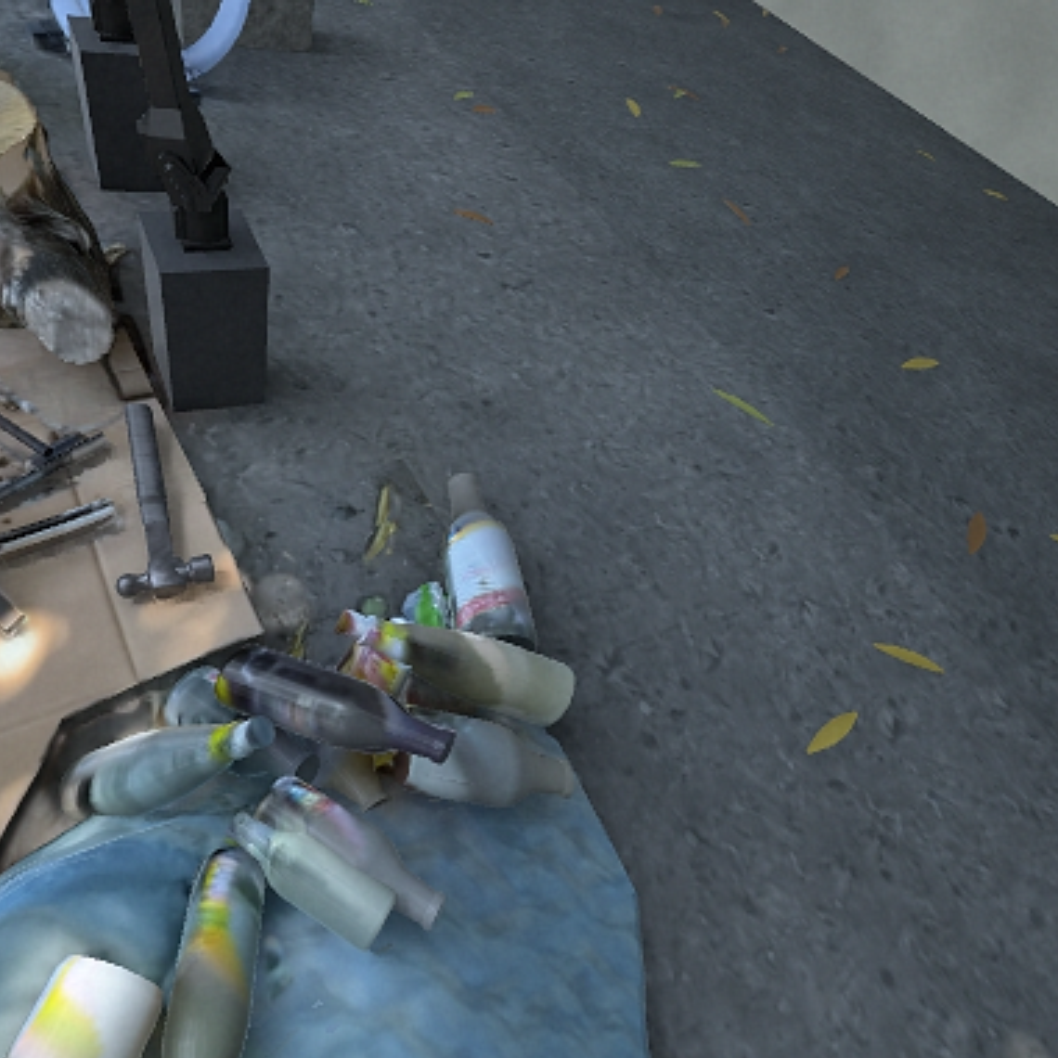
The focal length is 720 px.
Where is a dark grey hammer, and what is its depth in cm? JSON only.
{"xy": [137, 419], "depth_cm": 99.7}
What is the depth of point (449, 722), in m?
0.773
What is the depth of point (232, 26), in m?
1.660
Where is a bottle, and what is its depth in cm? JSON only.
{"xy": [204, 973], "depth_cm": 55.2}
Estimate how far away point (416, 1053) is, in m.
0.605
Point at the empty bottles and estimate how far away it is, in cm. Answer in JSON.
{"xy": [496, 772], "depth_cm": 75.8}
